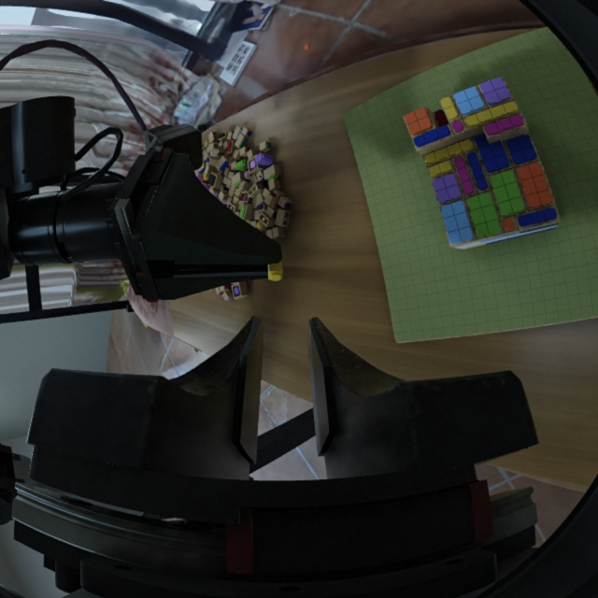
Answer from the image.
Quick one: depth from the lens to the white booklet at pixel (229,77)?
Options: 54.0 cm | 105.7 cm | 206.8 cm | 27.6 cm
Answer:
105.7 cm
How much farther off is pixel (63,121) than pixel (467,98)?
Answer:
2.4 cm
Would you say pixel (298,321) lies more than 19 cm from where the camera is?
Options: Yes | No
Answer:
Yes
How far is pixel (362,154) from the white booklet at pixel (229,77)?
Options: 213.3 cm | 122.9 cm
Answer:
122.9 cm
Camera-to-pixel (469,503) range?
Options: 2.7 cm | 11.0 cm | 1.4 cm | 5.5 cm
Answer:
2.7 cm
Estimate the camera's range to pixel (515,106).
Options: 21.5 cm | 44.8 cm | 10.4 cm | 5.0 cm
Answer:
10.4 cm
